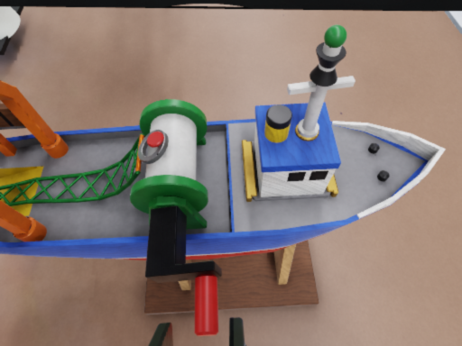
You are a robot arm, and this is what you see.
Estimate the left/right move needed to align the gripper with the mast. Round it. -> Just about 7 centimetres to the right.
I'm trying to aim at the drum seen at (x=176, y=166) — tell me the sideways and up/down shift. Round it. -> Move the gripper 3 centimetres to the left and 9 centimetres up.
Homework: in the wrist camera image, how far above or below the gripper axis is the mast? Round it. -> Move 13 centimetres up.
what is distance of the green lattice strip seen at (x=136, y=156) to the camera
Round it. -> Roughly 25 centimetres from the viewpoint.
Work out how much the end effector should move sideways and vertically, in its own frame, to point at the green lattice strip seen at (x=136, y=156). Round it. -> In gripper coordinates, pointing the fingers straight at the green lattice strip seen at (x=136, y=156) calls for a shift of 6 centimetres to the left and 9 centimetres up.
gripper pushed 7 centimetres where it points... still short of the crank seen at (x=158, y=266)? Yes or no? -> no
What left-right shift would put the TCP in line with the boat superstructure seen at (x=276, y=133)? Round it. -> From here, 4 centimetres to the right.
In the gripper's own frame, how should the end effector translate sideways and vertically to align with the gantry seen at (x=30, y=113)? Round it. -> The alignment correction needed for the gantry seen at (x=30, y=113) in the gripper's own frame is 15 centimetres to the left and 13 centimetres up.
